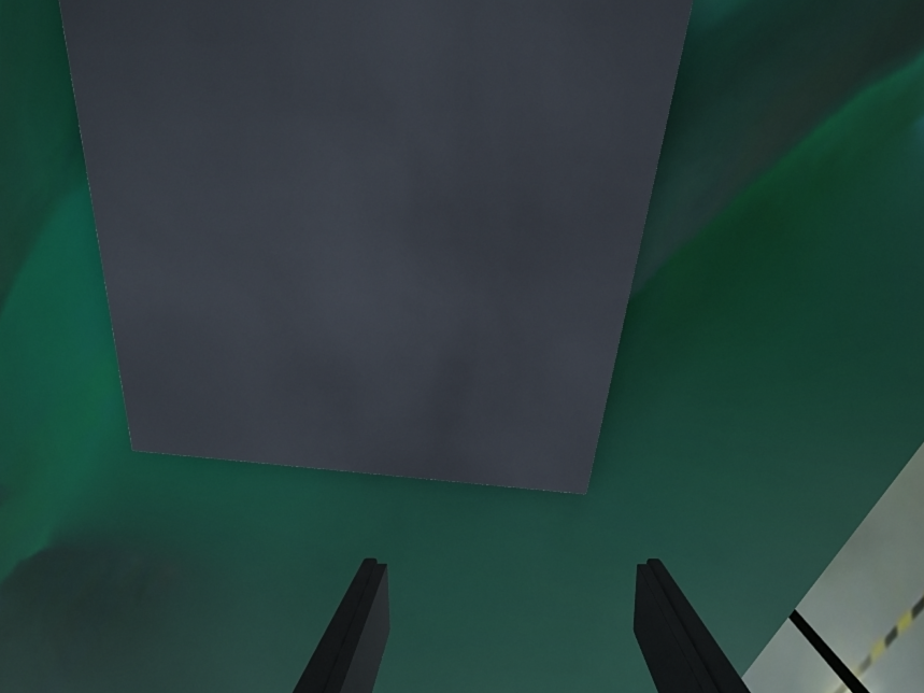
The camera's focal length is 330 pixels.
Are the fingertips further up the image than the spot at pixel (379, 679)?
Yes

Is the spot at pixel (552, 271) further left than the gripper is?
No

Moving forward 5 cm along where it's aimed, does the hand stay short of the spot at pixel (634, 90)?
No

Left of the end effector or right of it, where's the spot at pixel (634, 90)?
Right

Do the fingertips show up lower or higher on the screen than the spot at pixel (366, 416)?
Lower

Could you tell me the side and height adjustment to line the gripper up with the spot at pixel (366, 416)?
Left by 5.6 cm, up by 3.7 cm

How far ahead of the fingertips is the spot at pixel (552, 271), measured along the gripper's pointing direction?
3.3 cm

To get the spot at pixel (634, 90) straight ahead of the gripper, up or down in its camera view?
Up

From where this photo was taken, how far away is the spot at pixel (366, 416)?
13.2 cm

